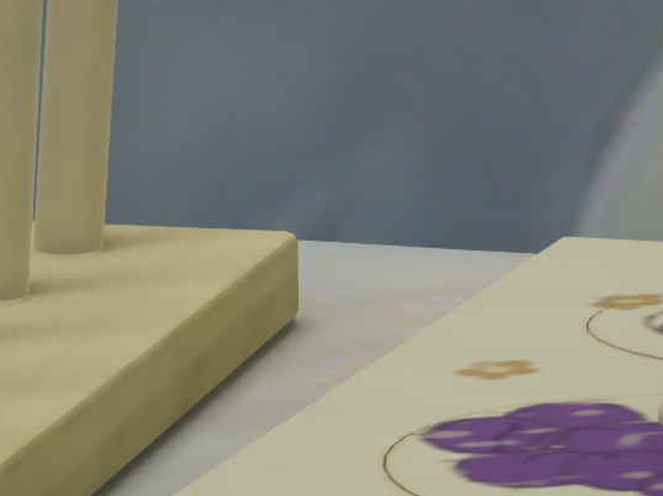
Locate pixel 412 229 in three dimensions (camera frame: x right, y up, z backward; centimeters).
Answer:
(1.1, 0.3, -51.3)

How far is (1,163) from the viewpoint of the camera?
1.282ft

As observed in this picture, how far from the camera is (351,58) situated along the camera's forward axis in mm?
518

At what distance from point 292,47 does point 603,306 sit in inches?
4.78

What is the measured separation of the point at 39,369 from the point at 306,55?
0.169 m

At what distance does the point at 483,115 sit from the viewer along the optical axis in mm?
507

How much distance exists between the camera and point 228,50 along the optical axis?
0.527 m

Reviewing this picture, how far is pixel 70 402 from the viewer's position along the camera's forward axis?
346 mm

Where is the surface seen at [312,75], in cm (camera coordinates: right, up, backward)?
(-0.3, 2.5, -52.1)

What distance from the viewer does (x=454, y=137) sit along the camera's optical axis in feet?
1.673

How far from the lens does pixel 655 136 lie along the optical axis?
19.44 inches

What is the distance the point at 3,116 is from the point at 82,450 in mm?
55

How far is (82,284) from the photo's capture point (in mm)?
402

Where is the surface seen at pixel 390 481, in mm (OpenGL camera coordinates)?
(5, -22, -335)

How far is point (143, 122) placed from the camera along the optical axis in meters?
0.534
